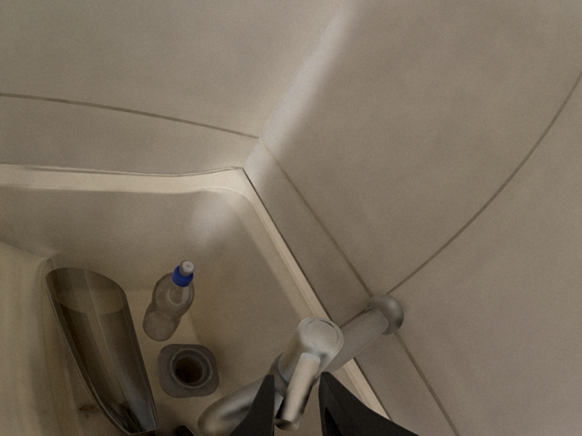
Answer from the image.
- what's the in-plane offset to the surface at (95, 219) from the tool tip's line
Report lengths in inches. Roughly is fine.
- 9 in to the left, 1 in up
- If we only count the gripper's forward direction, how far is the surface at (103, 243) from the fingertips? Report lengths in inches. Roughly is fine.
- 10 in
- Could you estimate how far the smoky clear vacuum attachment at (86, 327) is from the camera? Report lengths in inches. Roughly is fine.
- 11 in
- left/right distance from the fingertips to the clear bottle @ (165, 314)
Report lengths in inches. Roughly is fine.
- 6 in to the left
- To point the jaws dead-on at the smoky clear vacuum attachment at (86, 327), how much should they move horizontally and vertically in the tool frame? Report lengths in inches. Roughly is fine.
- 10 in to the left, 5 in down
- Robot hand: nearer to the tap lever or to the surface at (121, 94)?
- the tap lever
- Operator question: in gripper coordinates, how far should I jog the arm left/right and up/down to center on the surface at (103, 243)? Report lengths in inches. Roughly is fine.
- 10 in to the left, 1 in down
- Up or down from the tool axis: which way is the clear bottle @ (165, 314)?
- down
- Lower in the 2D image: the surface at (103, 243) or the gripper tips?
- the gripper tips
